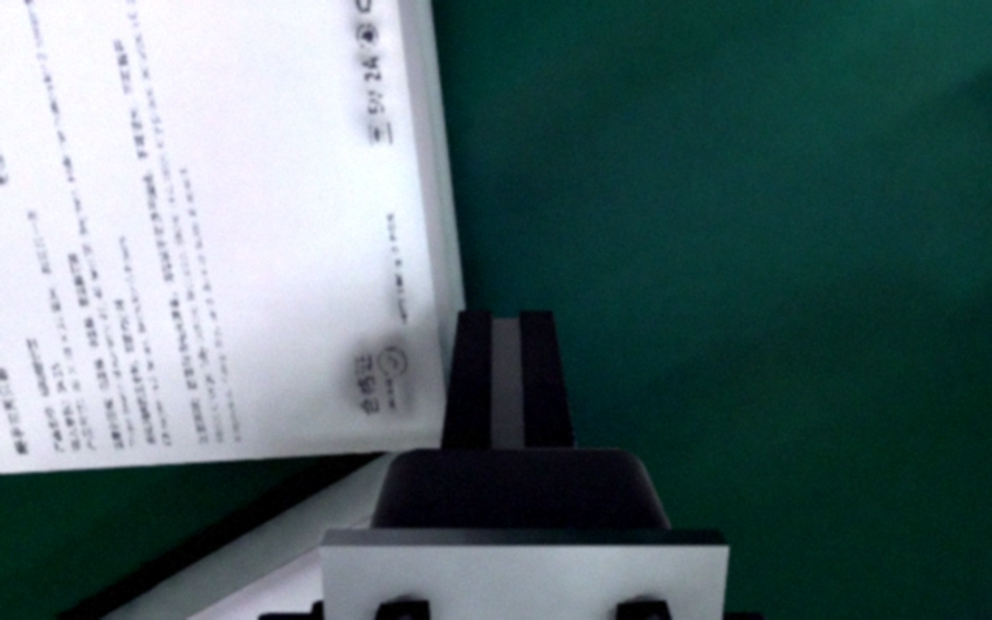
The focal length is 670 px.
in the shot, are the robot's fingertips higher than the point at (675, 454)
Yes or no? Yes.
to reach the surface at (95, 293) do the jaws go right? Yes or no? No.
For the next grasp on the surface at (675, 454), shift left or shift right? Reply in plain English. Right, I think.
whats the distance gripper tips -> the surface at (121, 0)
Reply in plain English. I'd put it at 0.107 metres.
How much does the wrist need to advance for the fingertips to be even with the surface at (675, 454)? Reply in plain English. I'd say 0.026 metres.
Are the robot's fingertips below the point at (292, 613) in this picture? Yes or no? No.
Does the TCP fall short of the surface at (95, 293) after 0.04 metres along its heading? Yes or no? No.
